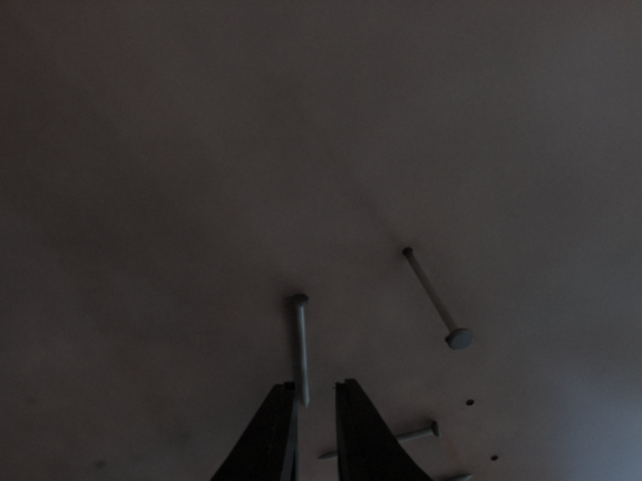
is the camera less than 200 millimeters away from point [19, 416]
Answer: yes
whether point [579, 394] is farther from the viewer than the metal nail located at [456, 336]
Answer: yes
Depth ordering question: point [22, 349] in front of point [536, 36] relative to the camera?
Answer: no
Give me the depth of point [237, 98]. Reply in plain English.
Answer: Maybe 78 millimeters.
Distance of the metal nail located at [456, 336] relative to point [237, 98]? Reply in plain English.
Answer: It's about 61 millimeters.
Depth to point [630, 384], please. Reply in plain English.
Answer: I'd say 119 millimeters.
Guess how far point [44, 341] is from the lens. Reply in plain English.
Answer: 99 millimeters, roughly.
